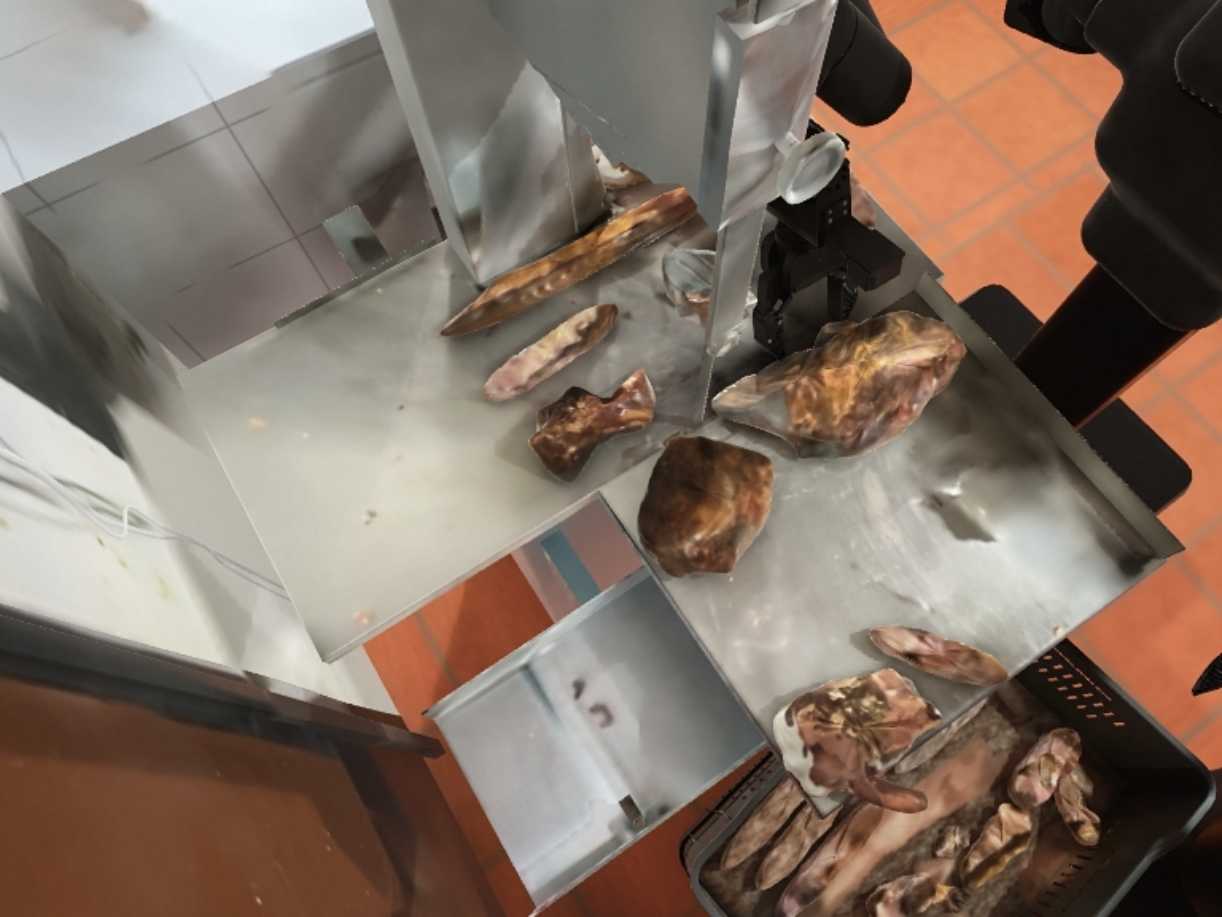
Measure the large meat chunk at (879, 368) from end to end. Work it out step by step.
Real size ≈ 22.9 cm
Edge pixels: (776, 434), (949, 324)
Apparent size = √((949 - 776)² + (434 - 324)²) = 205 px
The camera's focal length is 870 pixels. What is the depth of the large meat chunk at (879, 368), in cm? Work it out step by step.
Depth = focal length × real size / apparent size = 870 × 22.9 / 205 = 97.2 cm
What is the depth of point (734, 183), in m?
0.53
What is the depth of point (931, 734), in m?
0.88
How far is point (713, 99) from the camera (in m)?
0.49
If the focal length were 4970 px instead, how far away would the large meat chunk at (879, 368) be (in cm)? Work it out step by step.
Depth = focal length × real size / apparent size = 4970 × 22.9 / 205 = 555.2 cm
